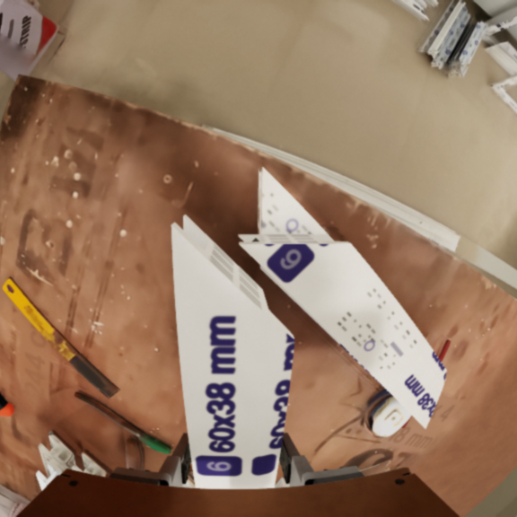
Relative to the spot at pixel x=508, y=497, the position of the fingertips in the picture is higher.
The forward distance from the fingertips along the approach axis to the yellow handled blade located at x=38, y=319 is 109 mm.
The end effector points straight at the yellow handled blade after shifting 222 mm left and 67 mm up.
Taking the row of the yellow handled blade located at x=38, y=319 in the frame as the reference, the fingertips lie below it.
